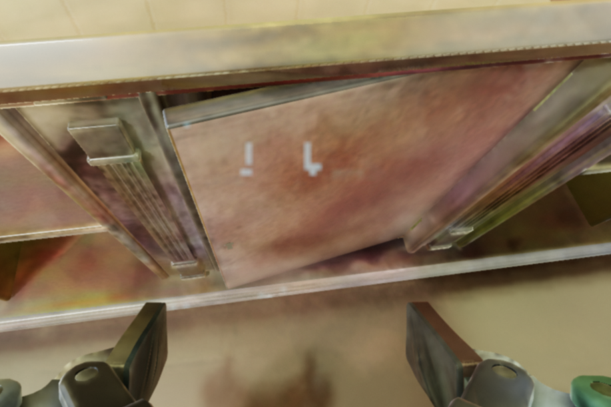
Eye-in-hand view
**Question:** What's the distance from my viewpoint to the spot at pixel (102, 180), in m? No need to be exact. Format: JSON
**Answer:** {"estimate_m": 0.15}

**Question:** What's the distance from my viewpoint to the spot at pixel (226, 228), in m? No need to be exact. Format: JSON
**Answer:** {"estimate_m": 0.18}

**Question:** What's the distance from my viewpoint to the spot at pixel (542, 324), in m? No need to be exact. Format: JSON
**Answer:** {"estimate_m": 0.29}

